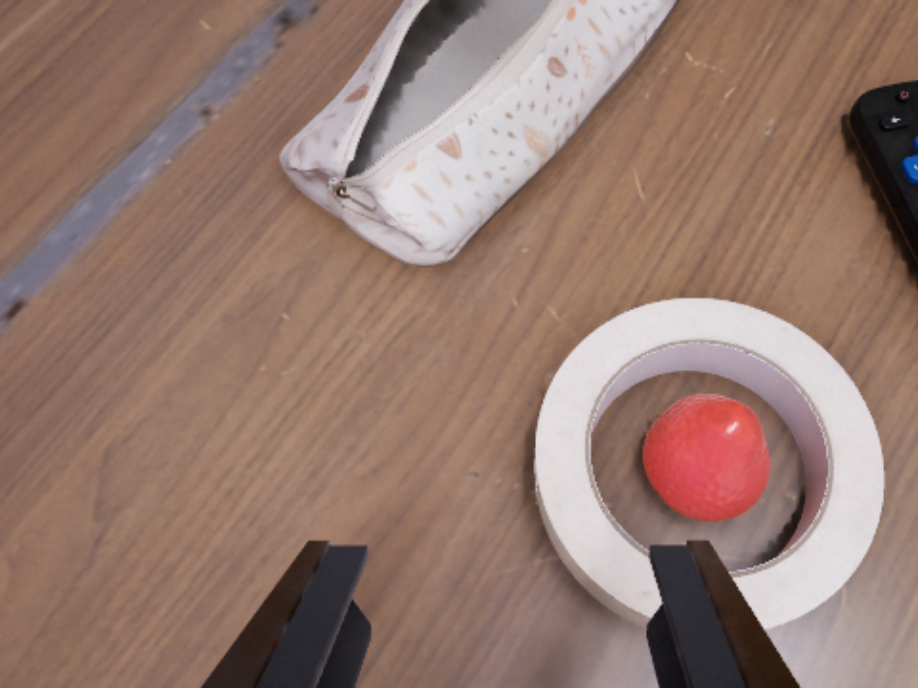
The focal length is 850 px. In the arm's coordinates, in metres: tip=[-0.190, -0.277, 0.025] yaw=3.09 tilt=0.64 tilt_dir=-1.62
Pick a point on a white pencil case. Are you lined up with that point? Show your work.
White pencil case: pixel (446, 123)
Where the gripper would land if lowered straight down: (517, 636)
Offset right in the image: about -0.027 m
Offset up in the image: about 0.176 m
Image right, in the arm's axes = (cos(yaw), sin(yaw)) = (cos(3.09), sin(3.09)) = (-0.999, 0.052)
Image up, in the arm's axes = (-sin(yaw), cos(yaw)) = (-0.052, -0.999)
Move = offset right * image right + offset up * image up = -0.027 * (-0.999, 0.052) + 0.176 * (-0.052, -0.999) = (0.018, -0.177) m
Goal = tip + move = (-0.190, -0.277) + (0.018, -0.177) = (-0.172, -0.454) m
Length of the move = sqrt(0.018^2 + (-0.177)^2) = 0.178 m
Lined up (within 0.02 m)? 0.178 >= 0.02, so no
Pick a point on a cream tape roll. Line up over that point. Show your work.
Cream tape roll: pixel (815, 392)
Where the gripper would land if lowered straight down: (517, 636)
Offset right in the image: about 0.100 m
Offset up in the image: about 0.076 m
Image right, in the arm's axes = (cos(yaw), sin(yaw)) = (cos(3.09), sin(3.09)) = (-0.999, 0.052)
Image up, in the arm's axes = (-sin(yaw), cos(yaw)) = (-0.052, -0.999)
Move = offset right * image right + offset up * image up = 0.100 * (-0.999, 0.052) + 0.076 * (-0.052, -0.999) = (-0.104, -0.071) m
Goal = tip + move = (-0.190, -0.277) + (-0.104, -0.071) = (-0.294, -0.348) m
Length of the move = sqrt((-0.104)^2 + (-0.071)^2) = 0.126 m
Lined up before moving (within 0.02 m)? 0.126 >= 0.02, so no
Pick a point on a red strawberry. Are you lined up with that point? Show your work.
Red strawberry: pixel (687, 467)
Where the gripper would land if lowered straight down: (517, 636)
Offset right in the image: about 0.053 m
Offset up in the image: about 0.048 m
Image right, in the arm's axes = (cos(yaw), sin(yaw)) = (cos(3.09), sin(3.09)) = (-0.999, 0.052)
Image up, in the arm's axes = (-sin(yaw), cos(yaw)) = (-0.052, -0.999)
Move = offset right * image right + offset up * image up = 0.053 * (-0.999, 0.052) + 0.048 * (-0.052, -0.999) = (-0.055, -0.045) m
Goal = tip + move = (-0.190, -0.277) + (-0.055, -0.045) = (-0.245, -0.322) m
Length of the move = sqrt((-0.055)^2 + (-0.045)^2) = 0.071 m
Lined up (within 0.02 m)? 0.071 >= 0.02, so no
